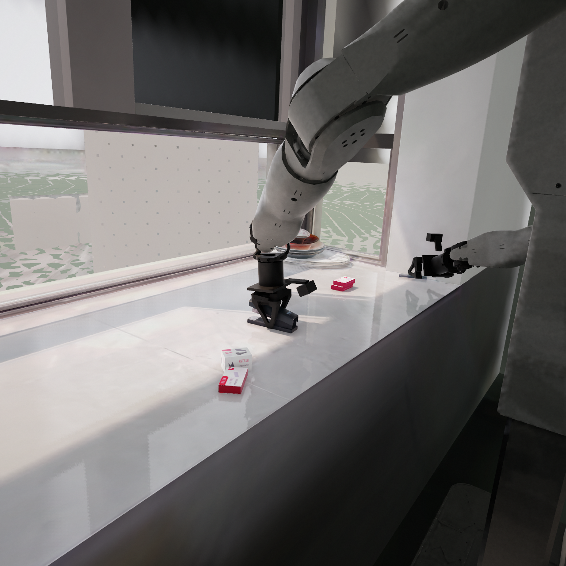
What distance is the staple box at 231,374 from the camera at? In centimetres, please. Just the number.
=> 79.5
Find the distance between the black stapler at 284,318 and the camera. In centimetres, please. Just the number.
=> 102.6
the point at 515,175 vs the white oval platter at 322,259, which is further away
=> white oval platter at 322,259
